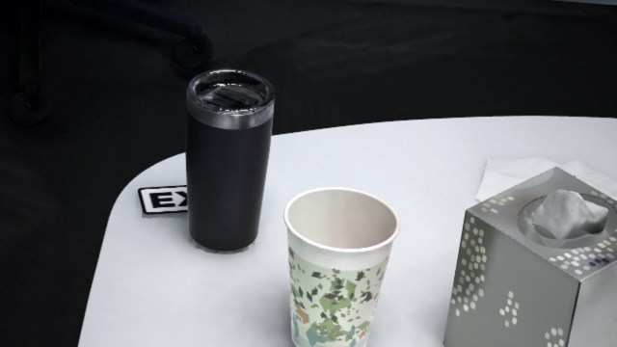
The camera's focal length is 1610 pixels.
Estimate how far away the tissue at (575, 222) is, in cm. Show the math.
True size ≈ 4.6 cm
Endpoints: (541, 204), (595, 233)
Size in the image = sqrt((595 - 541)^2 + (233 - 204)^2) = 61 px
Distance = focal length * true size / size in the image = 1610 * 4.6 / 61 = 121.4 cm
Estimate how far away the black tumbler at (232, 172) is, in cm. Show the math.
True size ≈ 6.6 cm
Endpoints: (186, 168), (265, 175)
Size in the image = sqrt((265 - 186)^2 + (175 - 168)^2) = 79 px
Distance = focal length * true size / size in the image = 1610 * 6.6 / 79 = 134.5 cm
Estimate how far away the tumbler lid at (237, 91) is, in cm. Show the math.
True size ≈ 7.1 cm
Endpoints: (188, 91), (274, 91)
Size in the image = 274 - 188 = 86 px
Distance = focal length * true size / size in the image = 1610 * 7.1 / 86 = 132.9 cm
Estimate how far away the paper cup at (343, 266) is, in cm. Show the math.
True size ≈ 7.4 cm
Endpoints: (289, 266), (386, 266)
Size in the image = 386 - 289 = 97 px
Distance = focal length * true size / size in the image = 1610 * 7.4 / 97 = 122.8 cm
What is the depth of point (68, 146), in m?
2.810
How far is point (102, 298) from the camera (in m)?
1.297
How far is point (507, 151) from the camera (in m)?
1.547
